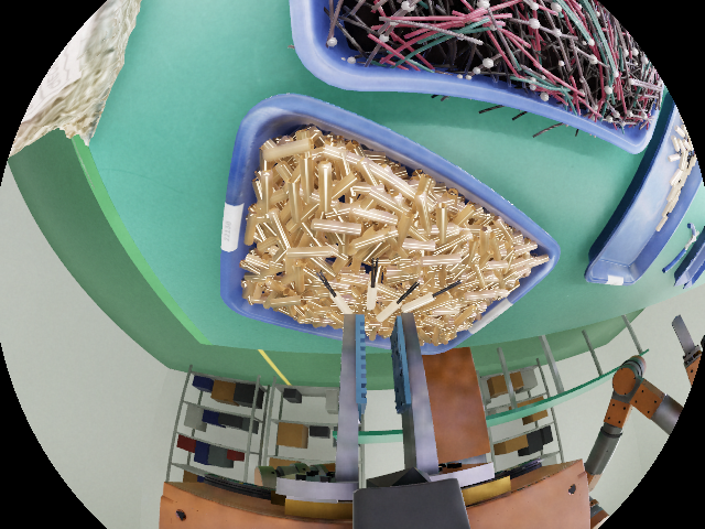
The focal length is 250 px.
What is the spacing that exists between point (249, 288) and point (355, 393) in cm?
11.7

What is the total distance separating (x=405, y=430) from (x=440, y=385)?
1.511 feet

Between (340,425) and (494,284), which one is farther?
(494,284)

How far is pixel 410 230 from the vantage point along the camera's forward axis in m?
0.12

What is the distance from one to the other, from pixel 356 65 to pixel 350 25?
2.0 cm

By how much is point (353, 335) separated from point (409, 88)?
0.334ft

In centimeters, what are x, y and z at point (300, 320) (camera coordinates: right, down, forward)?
(-4.0, 4.2, 18.2)

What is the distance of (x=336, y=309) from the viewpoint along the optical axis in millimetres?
170

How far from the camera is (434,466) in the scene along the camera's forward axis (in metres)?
0.06

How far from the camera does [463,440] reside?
376mm

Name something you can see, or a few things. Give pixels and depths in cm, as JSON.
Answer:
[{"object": "cream cylindrical component", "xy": [370, 299], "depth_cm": 15.0}, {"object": "blue tray", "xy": [629, 231], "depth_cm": 13.8}, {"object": "shiny sleeve", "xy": [440, 258], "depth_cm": 12.8}]

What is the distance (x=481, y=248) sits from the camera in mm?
132

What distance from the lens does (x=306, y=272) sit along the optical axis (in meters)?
0.14

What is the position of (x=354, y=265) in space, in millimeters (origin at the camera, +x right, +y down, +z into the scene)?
(1, 0, 149)

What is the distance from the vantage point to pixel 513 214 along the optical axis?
114 mm

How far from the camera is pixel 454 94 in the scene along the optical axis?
0.247ft

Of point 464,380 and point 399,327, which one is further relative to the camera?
point 464,380

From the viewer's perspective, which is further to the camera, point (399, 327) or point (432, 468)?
point (399, 327)
